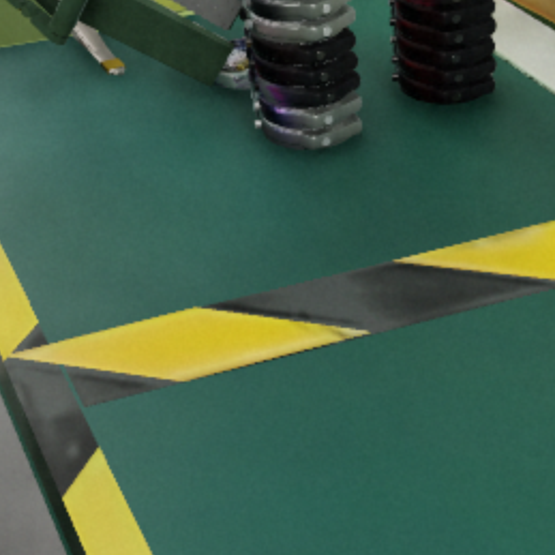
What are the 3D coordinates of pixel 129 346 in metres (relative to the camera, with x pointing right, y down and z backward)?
(-0.054, 0.025, -0.469)

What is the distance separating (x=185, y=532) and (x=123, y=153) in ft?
0.82

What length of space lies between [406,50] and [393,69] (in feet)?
0.14

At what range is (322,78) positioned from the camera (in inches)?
22.76

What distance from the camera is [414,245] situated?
1.733 feet

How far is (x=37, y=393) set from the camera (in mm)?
446

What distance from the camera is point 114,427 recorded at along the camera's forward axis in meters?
0.43

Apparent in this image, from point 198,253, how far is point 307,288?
0.05 m

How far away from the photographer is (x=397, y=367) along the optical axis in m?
0.46

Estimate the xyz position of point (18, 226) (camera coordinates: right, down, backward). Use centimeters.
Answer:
(-11.1, -2.2, -54.1)

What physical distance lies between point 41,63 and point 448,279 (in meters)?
0.28

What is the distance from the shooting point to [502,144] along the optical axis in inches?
23.60

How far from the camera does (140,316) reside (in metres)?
0.49

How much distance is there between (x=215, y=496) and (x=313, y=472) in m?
0.03

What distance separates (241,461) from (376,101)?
27.0 centimetres

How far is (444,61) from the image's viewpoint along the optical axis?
0.61m

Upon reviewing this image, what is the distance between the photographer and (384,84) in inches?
25.71

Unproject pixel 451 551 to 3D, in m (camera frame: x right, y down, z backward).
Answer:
(0.051, 0.081, -0.386)
